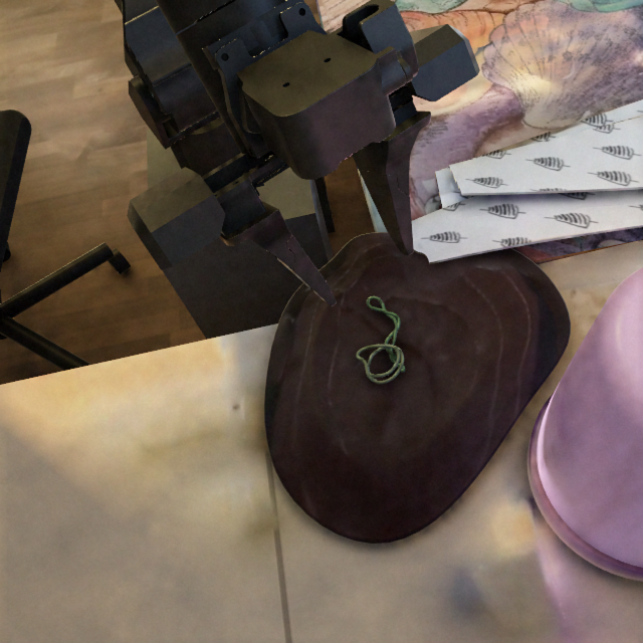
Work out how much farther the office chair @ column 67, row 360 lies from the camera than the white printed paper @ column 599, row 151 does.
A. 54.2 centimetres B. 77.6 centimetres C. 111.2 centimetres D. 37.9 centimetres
B
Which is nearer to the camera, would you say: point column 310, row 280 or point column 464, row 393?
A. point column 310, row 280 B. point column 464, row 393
A
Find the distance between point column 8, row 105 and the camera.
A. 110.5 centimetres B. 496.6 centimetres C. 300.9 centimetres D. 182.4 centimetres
D
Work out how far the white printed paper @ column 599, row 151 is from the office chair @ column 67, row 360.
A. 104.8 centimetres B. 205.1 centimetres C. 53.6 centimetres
A
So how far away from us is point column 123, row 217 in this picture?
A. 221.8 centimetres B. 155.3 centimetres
B
